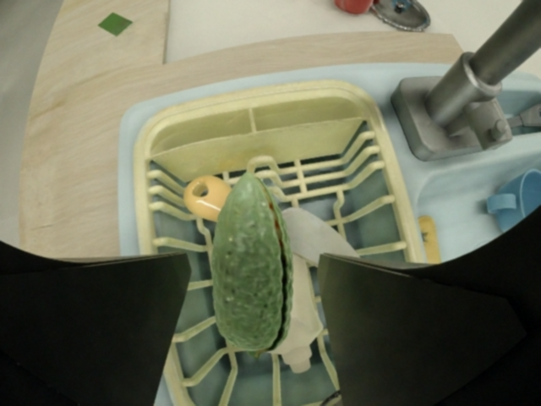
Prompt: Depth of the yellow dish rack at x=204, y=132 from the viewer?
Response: 162mm

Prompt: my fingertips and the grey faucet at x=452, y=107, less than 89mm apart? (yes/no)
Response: No

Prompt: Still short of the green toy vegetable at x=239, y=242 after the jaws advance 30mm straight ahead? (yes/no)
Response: No

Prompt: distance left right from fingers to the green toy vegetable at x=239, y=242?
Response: 7mm left

